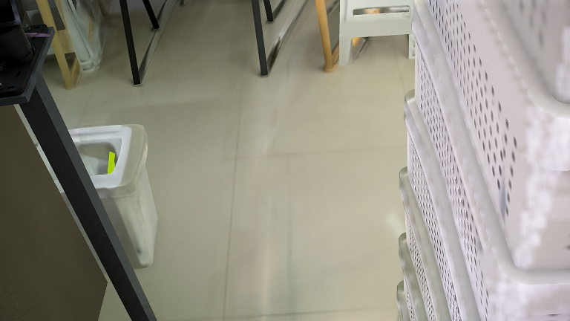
Ranking point (407, 184) and point (112, 250) by depth, the farther comes out as point (112, 250).
Ranking point (59, 186) and the white basket located at (500, 295) by depth, the farther comes out as point (59, 186).
Ranking point (471, 219) and point (141, 217) by depth, the farther comes out as point (141, 217).
